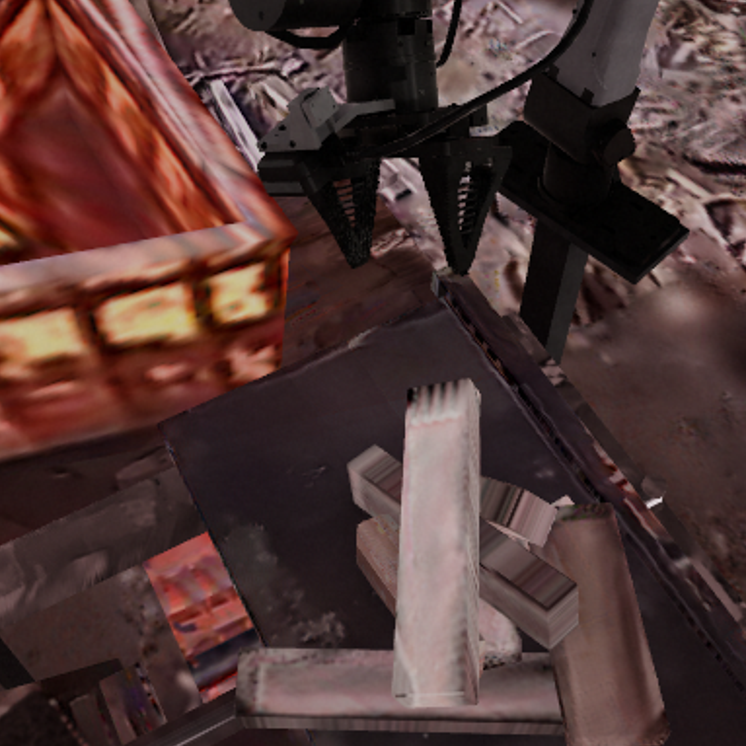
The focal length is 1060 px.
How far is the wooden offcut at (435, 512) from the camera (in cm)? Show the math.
Real span ≈ 23.1 cm
Edges: (435, 384), (435, 707)
Apparent span = 707 − 384 = 323 px
Depth = focal length × real span / apparent span = 1060 × 23.1 / 323 = 75.8 cm
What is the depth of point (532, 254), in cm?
108.9
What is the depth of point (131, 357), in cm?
98.7
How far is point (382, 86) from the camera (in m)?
0.64
